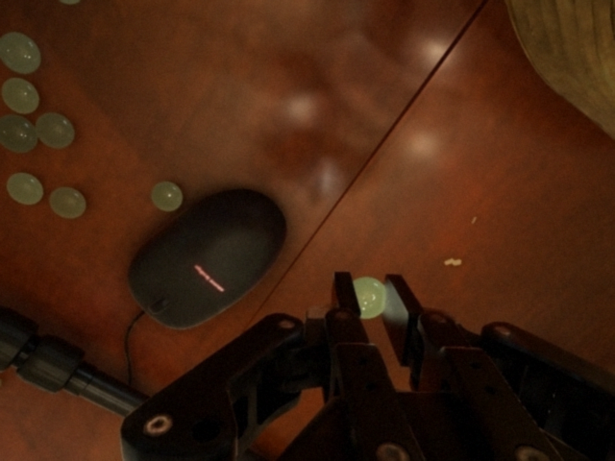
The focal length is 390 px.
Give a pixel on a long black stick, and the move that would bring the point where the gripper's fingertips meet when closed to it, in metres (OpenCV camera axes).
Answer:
(20,351), offset (-0.196, 0.043, 0.061)

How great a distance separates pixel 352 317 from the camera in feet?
0.41

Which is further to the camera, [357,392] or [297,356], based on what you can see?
[297,356]

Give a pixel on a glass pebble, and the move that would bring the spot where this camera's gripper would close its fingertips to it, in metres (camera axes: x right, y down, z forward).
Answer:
[33,189], offset (-0.181, -0.052, 0.050)

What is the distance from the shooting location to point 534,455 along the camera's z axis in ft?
0.23

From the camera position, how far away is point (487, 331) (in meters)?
0.12

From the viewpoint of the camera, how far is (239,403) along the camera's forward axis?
0.10 meters

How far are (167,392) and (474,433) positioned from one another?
0.07m

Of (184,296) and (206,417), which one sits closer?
(206,417)

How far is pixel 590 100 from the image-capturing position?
0.471 ft

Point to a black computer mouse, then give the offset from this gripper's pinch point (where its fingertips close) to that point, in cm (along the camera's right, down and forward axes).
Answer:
[240, 230], offset (-6.2, -2.9, 4.6)

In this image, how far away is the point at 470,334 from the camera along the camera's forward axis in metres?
0.13

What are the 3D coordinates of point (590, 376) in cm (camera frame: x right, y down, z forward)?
(7.3, 3.8, 10.0)

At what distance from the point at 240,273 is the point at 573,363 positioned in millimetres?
161

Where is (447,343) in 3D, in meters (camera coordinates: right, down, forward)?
(0.040, 0.032, 0.112)

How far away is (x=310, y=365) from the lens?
11.9 cm

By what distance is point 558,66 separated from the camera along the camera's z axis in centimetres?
13.4

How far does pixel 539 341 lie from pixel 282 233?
0.490 ft

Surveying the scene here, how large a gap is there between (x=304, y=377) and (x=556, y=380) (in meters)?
0.07

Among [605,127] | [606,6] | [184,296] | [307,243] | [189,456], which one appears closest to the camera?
[189,456]
